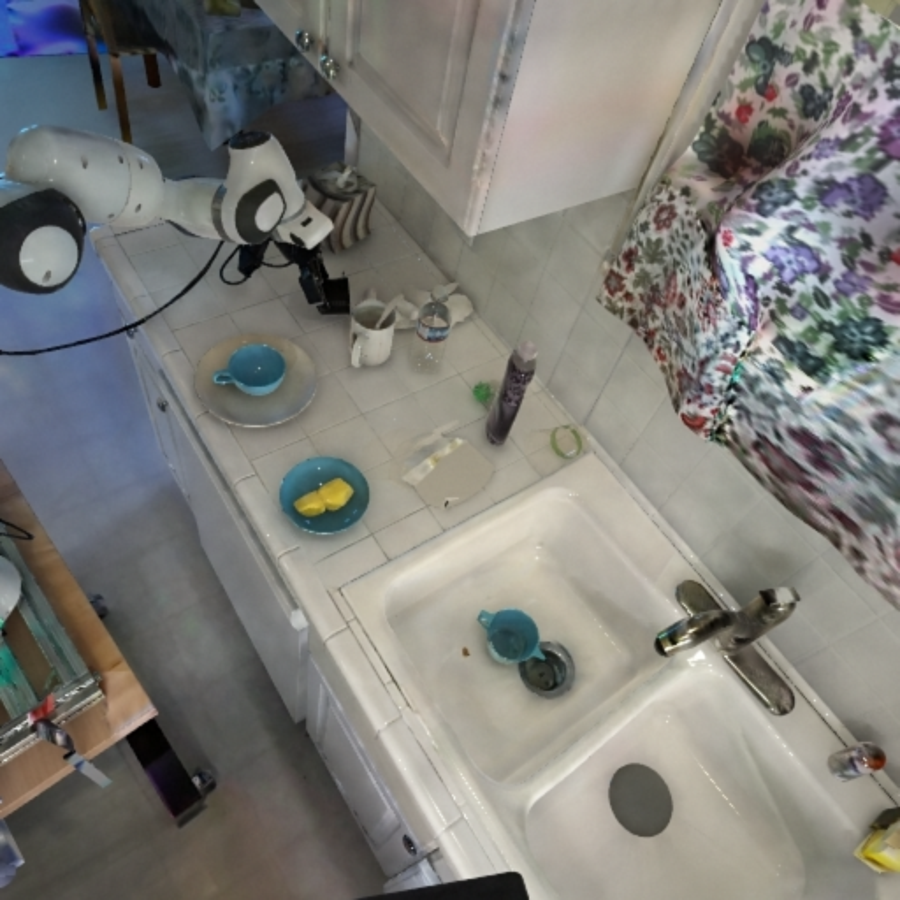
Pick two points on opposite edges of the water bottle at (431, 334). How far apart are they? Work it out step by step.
True size ≈ 6.2 cm
Edge pixels: (415, 331), (447, 337)
Size in the image = sqrt((447 - 415)^2 + (337 - 331)^2) = 33 px
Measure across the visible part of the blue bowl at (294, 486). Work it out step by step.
True size ≈ 14.4 cm
Edge pixels: (279, 495), (368, 495)
Size in the image = 368 - 279 = 89 px
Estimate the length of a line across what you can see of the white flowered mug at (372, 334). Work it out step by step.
True size ≈ 12.6 cm
Edge pixels: (372, 298), (372, 365)
Size in the image = 365 - 298 = 67 px
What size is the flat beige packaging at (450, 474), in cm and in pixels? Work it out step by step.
True size ≈ 12.9 cm
Edge pixels: (421, 446), (471, 495)
Size in the image = sqrt((471 - 421)^2 + (495 - 446)^2) = 70 px
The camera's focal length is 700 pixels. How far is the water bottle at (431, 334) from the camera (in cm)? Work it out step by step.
Distance from the camera = focal length * true size / size in the image = 700 * 6.2 / 33 = 131.5 cm
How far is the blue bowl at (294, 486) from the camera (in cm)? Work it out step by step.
Distance from the camera = focal length * true size / size in the image = 700 * 14.4 / 89 = 113.3 cm
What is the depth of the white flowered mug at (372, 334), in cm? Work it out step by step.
Distance from the camera = focal length * true size / size in the image = 700 * 12.6 / 67 = 131.6 cm
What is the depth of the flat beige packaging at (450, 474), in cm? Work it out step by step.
Distance from the camera = focal length * true size / size in the image = 700 * 12.9 / 70 = 129.0 cm
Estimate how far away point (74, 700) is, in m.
1.027
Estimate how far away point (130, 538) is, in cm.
204.8
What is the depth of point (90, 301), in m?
2.514
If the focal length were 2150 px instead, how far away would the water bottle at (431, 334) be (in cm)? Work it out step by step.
Distance from the camera = focal length * true size / size in the image = 2150 * 6.2 / 33 = 403.9 cm
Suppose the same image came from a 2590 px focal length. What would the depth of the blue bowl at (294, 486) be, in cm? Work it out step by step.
Distance from the camera = focal length * true size / size in the image = 2590 * 14.4 / 89 = 419.1 cm
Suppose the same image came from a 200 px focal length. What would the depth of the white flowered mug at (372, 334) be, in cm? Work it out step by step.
Distance from the camera = focal length * true size / size in the image = 200 * 12.6 / 67 = 37.6 cm
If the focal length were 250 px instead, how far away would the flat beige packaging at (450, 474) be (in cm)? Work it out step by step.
Distance from the camera = focal length * true size / size in the image = 250 * 12.9 / 70 = 46.1 cm
